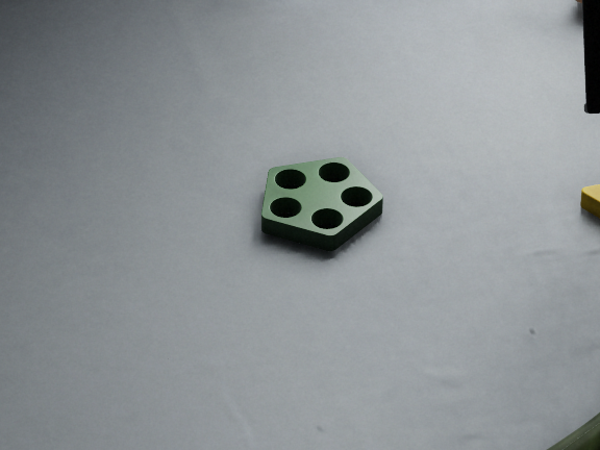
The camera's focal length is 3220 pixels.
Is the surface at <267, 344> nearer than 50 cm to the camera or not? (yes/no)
no
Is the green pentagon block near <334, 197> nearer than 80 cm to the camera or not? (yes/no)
no
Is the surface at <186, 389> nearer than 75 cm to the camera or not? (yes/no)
no
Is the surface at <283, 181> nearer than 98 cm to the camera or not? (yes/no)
no
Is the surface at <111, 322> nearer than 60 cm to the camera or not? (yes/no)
no
